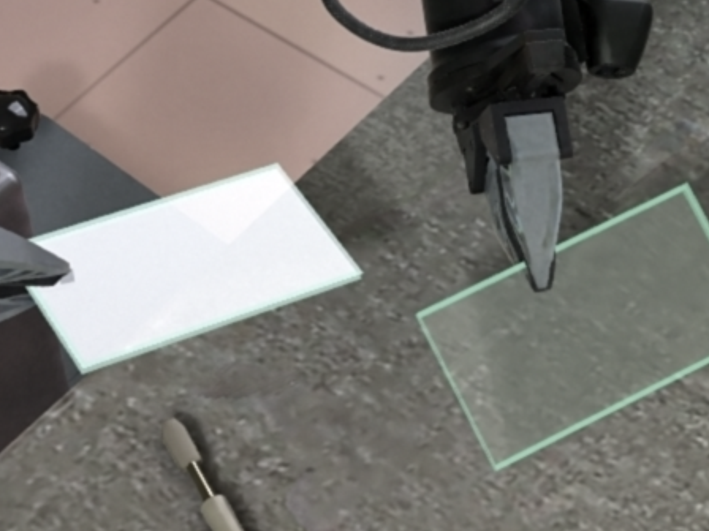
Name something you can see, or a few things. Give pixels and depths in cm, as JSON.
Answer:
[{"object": "glass pane", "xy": [546, 383], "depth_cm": 108.2}]

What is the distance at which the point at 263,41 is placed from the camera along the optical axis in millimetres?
2346

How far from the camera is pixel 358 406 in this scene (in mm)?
1117

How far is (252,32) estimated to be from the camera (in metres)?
2.35

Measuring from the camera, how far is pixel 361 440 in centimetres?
110.4

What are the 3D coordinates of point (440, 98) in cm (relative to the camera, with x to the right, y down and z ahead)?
(4.4, -8.5, 110.9)

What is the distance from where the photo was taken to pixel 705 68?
1.25 meters

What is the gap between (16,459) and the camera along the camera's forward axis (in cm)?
110.5

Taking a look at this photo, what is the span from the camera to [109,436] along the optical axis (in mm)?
1111

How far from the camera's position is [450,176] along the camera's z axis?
47.56 inches

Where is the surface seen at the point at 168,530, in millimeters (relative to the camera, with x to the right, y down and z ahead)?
(-91, 130, 1076)
